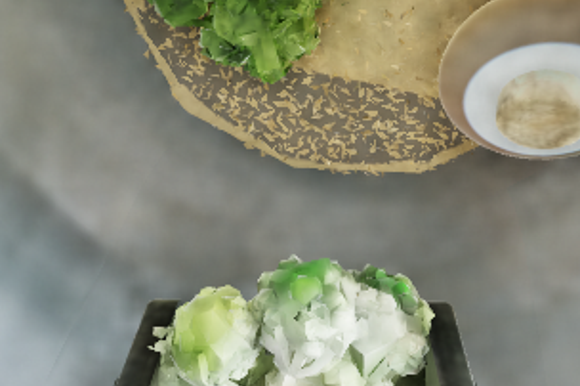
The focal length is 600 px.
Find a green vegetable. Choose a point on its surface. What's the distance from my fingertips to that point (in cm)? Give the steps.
Where the fingertips would meet: pixel (303, 317), depth ≈ 14.0 cm
Green vegetable: pixel (338, 337), depth ≈ 11.3 cm
Ahead = object depth - fingertip depth = 11.3 - 14.0 = -2.7 cm
Right of the fingertips ≈ 0.8 cm
Down from the fingertips ≈ -0.4 cm
Total distance = √(ahead² + right² + down²) = √((-2.7)² + 0.8² + (-0.4)²) = 2.8 cm
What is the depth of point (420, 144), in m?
0.219
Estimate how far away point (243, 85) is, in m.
0.211
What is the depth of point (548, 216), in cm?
20.2
